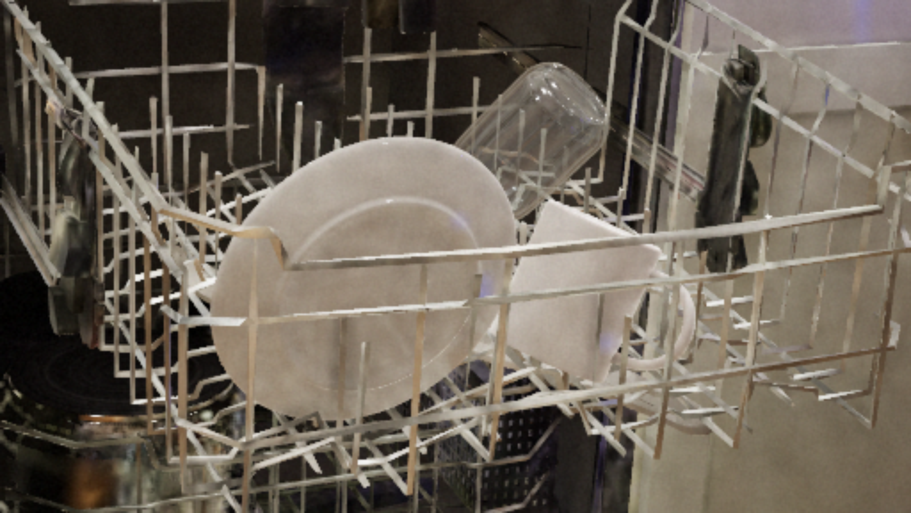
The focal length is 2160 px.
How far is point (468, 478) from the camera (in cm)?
197.6
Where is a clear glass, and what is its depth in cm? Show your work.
Position in the image: (547, 134)
Edge pixels: (500, 97), (572, 174)
Size in pixels = √((572 − 500)² + (174 − 97)²) = 105 px
Actual size ≈ 7.5 cm
Distance from the camera = focal length × actual size ÷ size in pixels = 2160 × 7.5 ÷ 105 = 154.3 cm
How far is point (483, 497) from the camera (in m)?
1.954
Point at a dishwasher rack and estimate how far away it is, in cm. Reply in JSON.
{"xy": [283, 485], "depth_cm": 180.3}
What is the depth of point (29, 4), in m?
2.162
